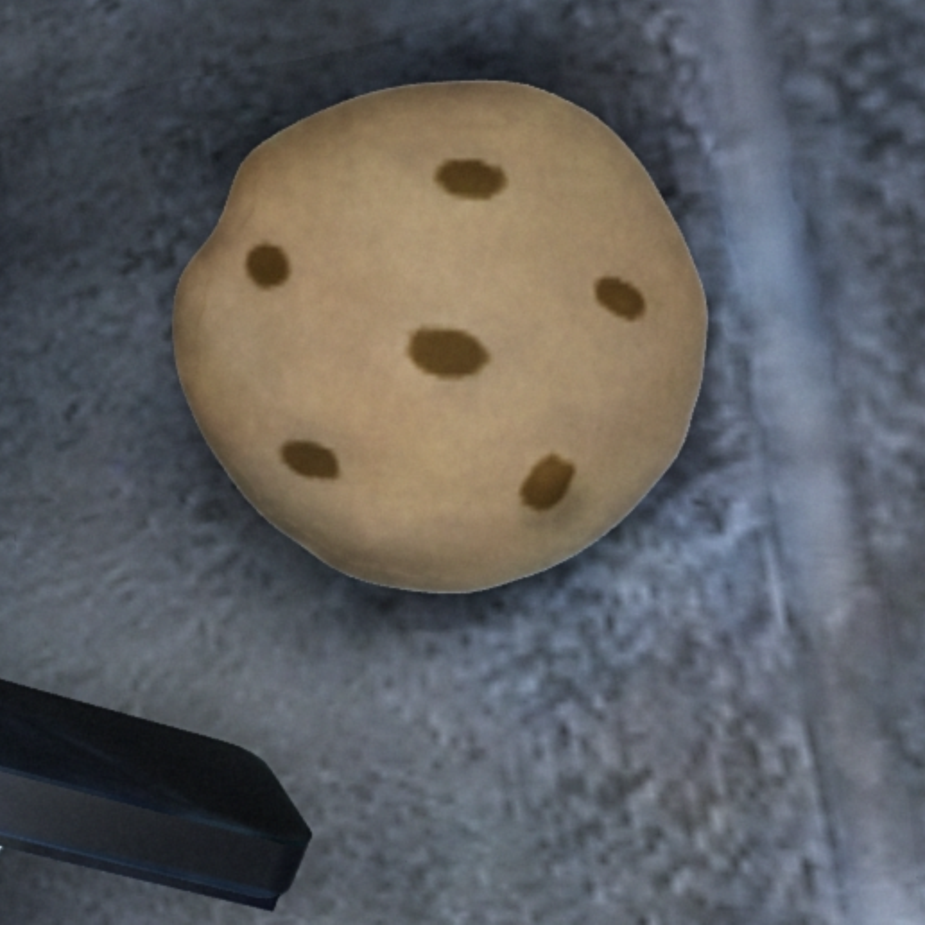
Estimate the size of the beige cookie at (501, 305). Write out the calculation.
Physical span ≈ 5.1 cm
Edge pixels: (211, 451), (673, 220)
Span in the image = sqrt((673 - 211)^2 + (451 - 220)^2) = 517 px
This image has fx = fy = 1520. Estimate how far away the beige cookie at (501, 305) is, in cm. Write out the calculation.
Distance from the camera = focal length * physical span / span in the image = 1520 * 5.1 / 517 = 15.0 cm
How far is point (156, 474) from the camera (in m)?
0.183
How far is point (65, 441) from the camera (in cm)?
18.8
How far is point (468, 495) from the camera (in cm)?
14.5
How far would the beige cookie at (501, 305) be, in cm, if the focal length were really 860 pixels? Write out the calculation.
Distance from the camera = focal length * physical span / span in the image = 860 * 5.1 / 517 = 8.5 cm
